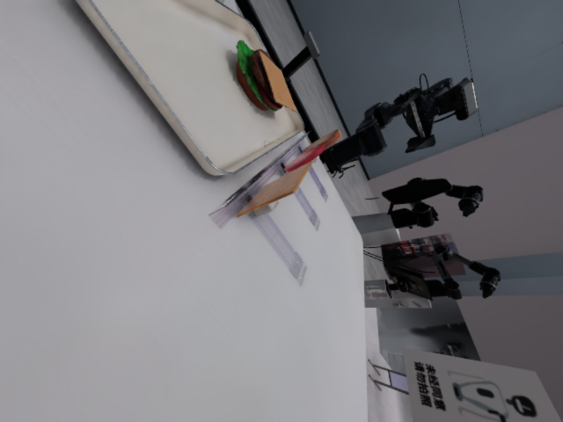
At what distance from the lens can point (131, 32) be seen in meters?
0.181

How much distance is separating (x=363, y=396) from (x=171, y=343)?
0.397 m

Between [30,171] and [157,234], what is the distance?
0.077m

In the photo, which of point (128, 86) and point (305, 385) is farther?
point (305, 385)

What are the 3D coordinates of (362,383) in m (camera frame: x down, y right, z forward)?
(0.337, 0.159, 0.340)

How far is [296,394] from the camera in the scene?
208mm

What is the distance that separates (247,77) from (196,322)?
353 millimetres

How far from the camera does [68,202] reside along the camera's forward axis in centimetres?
11.3

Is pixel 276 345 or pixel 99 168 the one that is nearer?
pixel 99 168

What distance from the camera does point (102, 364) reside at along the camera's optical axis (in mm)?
104

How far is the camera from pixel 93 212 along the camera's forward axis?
0.397ft

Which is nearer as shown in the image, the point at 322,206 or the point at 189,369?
the point at 189,369

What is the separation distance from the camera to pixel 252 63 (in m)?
0.295

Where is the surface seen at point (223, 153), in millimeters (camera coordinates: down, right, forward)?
(-76, -78, 232)

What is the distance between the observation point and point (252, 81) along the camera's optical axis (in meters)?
0.315

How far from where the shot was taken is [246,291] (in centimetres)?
19.8

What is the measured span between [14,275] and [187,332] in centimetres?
10.5
